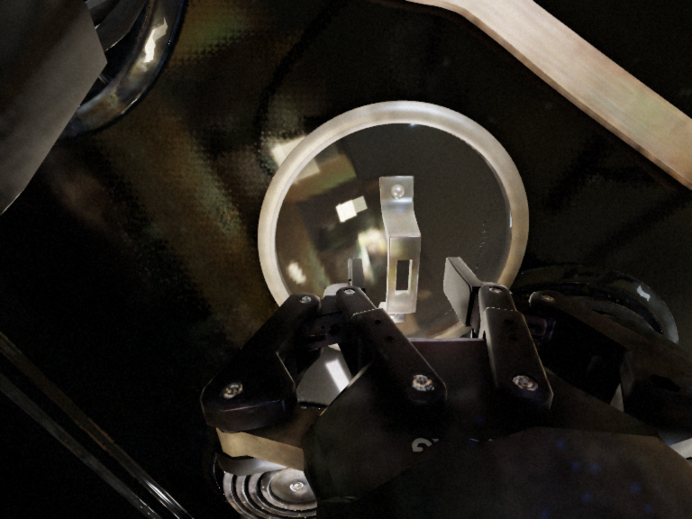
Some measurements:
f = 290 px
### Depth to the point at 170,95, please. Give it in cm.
~16.7 centimetres

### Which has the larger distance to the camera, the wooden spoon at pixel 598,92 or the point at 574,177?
the point at 574,177

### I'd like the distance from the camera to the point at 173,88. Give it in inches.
~6.5 inches

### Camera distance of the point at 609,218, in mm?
~199 millimetres

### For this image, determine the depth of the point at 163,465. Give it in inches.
~11.4 inches

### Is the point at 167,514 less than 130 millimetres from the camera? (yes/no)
no

